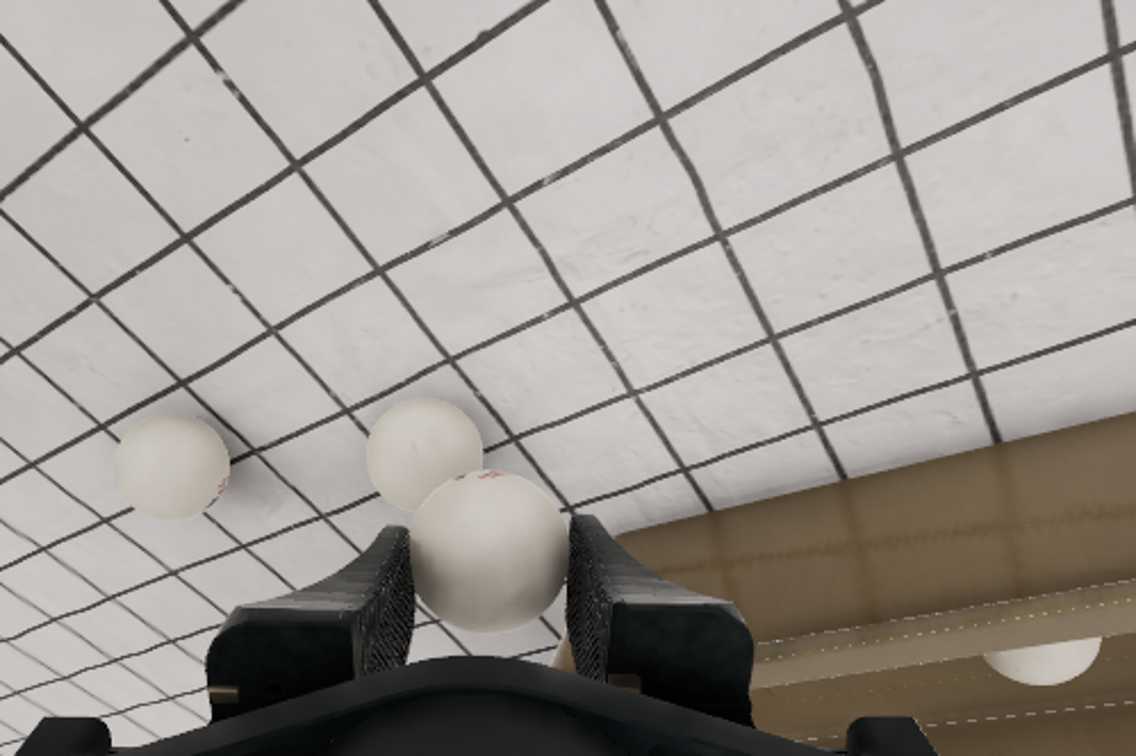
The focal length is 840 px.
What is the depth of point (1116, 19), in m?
0.188
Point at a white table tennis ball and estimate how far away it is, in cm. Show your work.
Position in the image: (169, 474)
Edges: (171, 412), (171, 521)
Apparent size = 521 - 412 = 109 px
Real size ~ 3.9 cm
Distance from the camera = focal length * real size / apparent size = 840 * 3.9 / 109 = 30.1 cm
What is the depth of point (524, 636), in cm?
38.8
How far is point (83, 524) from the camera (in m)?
0.375
